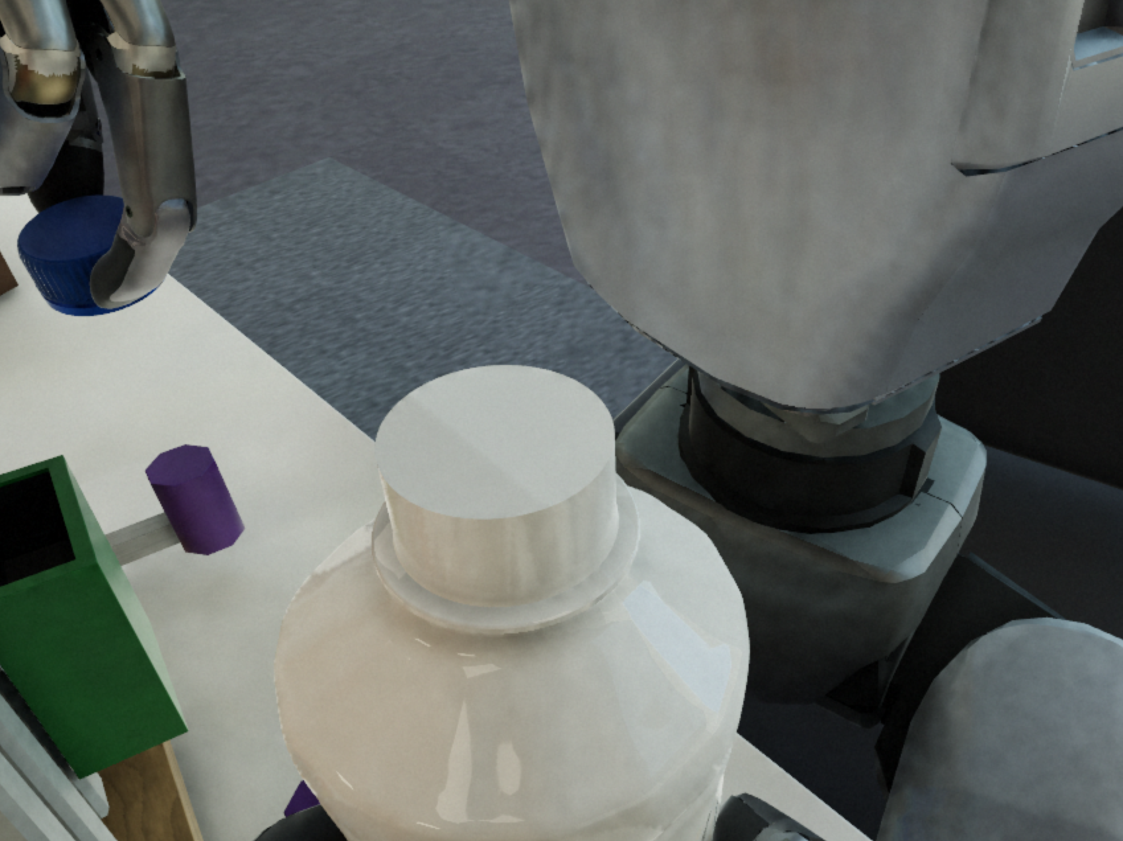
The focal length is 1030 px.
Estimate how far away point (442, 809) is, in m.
0.117
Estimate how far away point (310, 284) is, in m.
1.959
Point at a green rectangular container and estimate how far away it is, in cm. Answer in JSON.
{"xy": [52, 607], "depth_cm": 20.6}
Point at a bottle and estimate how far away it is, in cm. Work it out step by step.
Location: (590, 616)
Edges: (276, 699), (731, 747)
Size in pixels = √((731 − 276)² + (747 − 699)²) = 458 px
True size ≈ 5.7 cm
Distance = focal length × true size / size in pixels = 1030 × 5.7 / 458 = 12.8 cm
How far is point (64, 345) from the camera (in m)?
0.463
